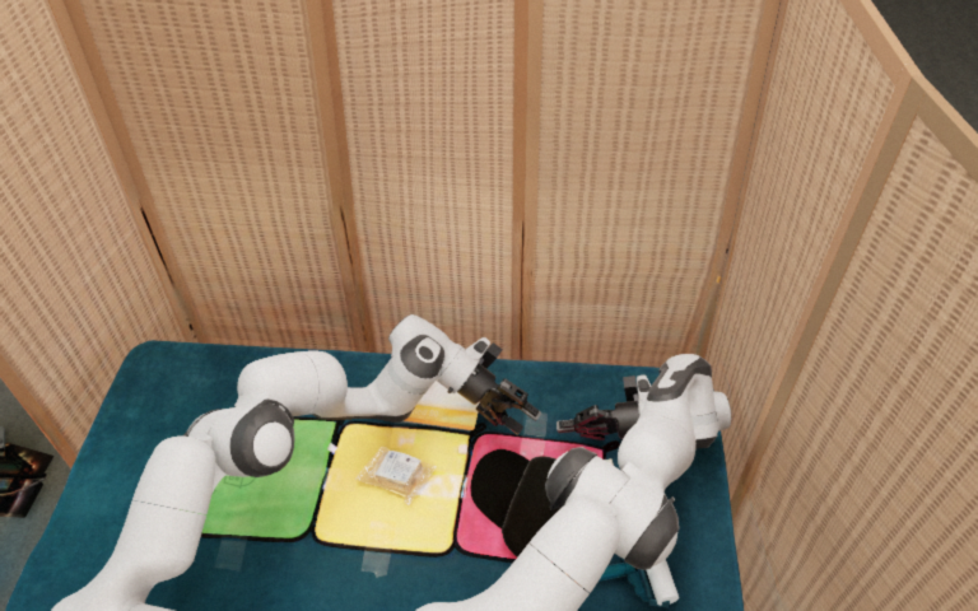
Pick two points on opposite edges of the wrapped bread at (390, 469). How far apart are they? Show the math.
Physical span ≈ 12.7 cm
Opposite edges: (370, 459), (422, 485)
Span in the image = √((422 - 370)² + (485 - 459)²) = 58 px
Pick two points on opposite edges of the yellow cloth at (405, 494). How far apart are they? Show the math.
Physical span ≈ 29.3 cm
Opposite edges: (322, 478), (456, 505)
Span in the image = √((456 - 322)² + (505 - 478)²) = 137 px
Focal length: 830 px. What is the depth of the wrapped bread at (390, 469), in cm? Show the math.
Distance from the camera = focal length · physical span / span in the image = 830 · 12.7 / 58 = 181.7 cm
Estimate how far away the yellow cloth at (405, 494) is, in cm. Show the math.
Distance from the camera = focal length · physical span / span in the image = 830 · 29.3 / 137 = 177.5 cm
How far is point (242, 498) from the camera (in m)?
1.74
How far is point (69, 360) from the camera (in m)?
2.07
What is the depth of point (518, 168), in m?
1.70
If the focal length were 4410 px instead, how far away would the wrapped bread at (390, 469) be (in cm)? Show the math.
Distance from the camera = focal length · physical span / span in the image = 4410 · 12.7 / 58 = 965.6 cm
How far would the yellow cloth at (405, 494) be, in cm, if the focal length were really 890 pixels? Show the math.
Distance from the camera = focal length · physical span / span in the image = 890 · 29.3 / 137 = 190.3 cm
